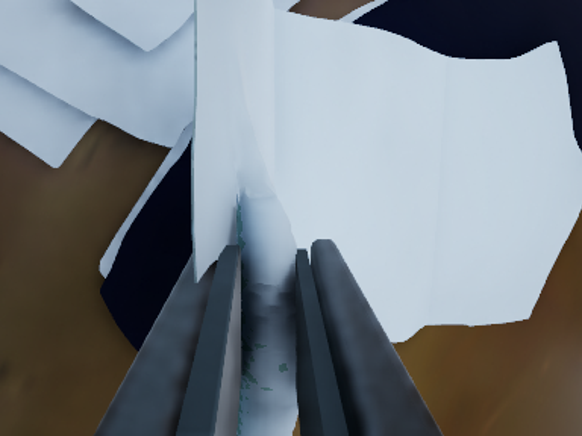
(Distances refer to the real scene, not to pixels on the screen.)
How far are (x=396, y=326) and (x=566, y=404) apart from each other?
8.75 inches

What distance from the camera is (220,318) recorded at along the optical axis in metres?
0.05

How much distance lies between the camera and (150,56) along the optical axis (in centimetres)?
24.0

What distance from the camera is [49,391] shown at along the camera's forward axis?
0.774 ft

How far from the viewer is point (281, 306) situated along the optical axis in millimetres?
73

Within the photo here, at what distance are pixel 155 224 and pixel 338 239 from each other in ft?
0.33

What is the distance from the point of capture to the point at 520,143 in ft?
1.17

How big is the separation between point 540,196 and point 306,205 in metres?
0.23

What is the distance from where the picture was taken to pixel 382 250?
29.6cm

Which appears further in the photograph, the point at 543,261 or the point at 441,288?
the point at 543,261

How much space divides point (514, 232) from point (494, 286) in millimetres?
44

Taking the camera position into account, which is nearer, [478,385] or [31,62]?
[31,62]

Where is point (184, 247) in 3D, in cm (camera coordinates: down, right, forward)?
(1.6, -6.0, 26.0)

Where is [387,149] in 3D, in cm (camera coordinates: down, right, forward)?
(-4.1, 5.6, 28.3)

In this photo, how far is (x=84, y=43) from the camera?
226 millimetres

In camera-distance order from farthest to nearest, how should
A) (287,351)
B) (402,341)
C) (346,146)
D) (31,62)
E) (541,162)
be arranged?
(541,162) > (402,341) > (346,146) > (31,62) > (287,351)

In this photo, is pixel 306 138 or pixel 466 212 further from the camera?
pixel 466 212

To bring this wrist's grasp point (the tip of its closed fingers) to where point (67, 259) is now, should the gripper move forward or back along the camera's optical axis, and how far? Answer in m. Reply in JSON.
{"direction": "forward", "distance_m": 0.155}

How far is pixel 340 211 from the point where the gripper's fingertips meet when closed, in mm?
184

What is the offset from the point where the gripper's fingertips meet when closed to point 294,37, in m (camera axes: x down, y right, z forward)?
(-0.098, 0.006, 0.138)

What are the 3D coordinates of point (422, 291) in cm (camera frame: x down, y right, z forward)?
(5.1, 9.1, 33.7)

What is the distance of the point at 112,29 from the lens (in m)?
0.22

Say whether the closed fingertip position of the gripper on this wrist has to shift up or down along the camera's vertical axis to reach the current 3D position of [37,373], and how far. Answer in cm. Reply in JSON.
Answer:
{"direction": "down", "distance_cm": 6.5}

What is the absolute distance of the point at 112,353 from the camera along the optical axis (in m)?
0.25

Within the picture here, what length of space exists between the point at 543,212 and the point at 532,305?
0.08 metres

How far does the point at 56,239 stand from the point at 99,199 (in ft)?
0.10

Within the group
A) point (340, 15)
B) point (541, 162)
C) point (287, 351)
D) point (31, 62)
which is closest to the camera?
point (287, 351)
